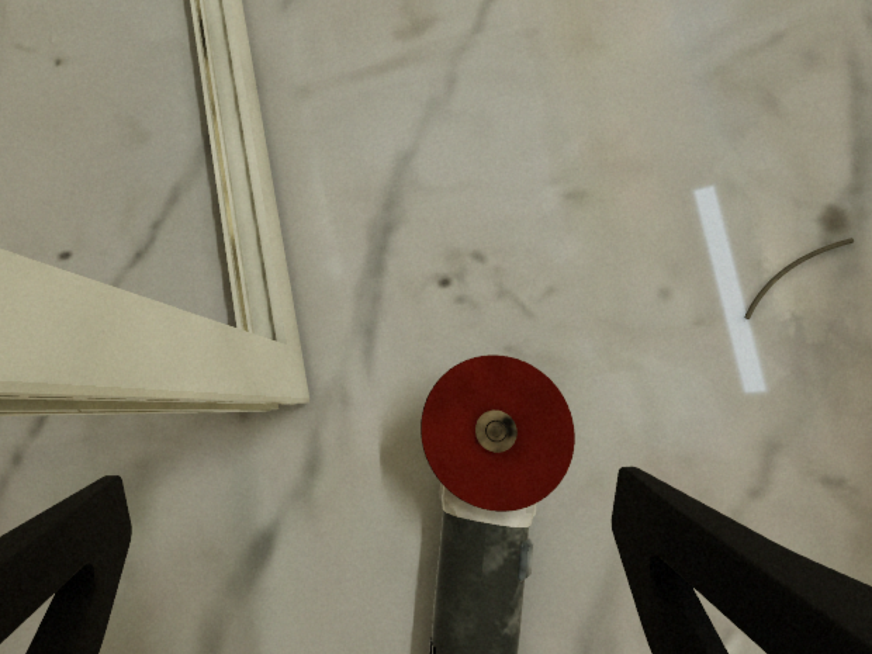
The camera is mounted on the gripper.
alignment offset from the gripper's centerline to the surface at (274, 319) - 7.4 cm to the left / 13.9 cm down
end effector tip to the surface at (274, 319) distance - 38.7 cm
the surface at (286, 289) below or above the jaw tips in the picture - above
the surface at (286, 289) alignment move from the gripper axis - 6.9 cm to the left / 12.8 cm down
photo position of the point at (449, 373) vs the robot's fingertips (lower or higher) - higher
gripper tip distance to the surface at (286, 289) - 41.8 cm
